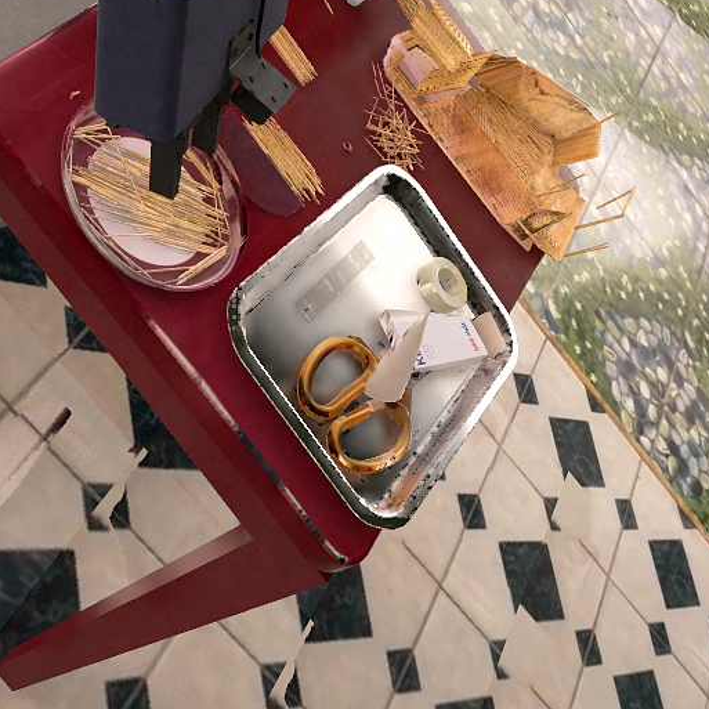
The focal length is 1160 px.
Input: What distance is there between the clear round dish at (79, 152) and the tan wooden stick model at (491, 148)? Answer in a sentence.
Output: The distance from the clear round dish at (79, 152) to the tan wooden stick model at (491, 148) is 44.0 cm.
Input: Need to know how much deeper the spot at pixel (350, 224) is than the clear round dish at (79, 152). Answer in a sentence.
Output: The spot at pixel (350, 224) sits deeper in the scene than the clear round dish at (79, 152), by 17.8 cm.
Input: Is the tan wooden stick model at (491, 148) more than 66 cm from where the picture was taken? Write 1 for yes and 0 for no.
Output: 1
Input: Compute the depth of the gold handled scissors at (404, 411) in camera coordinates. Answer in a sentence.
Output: The gold handled scissors at (404, 411) sits 90.1 cm from the camera.
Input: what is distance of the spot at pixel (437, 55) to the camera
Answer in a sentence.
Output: Measured from the camera, the spot at pixel (437, 55) is 105.6 cm away.
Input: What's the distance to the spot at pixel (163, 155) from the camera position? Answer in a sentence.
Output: Seen from the camera, the spot at pixel (163, 155) lies at a depth of 65.1 cm.
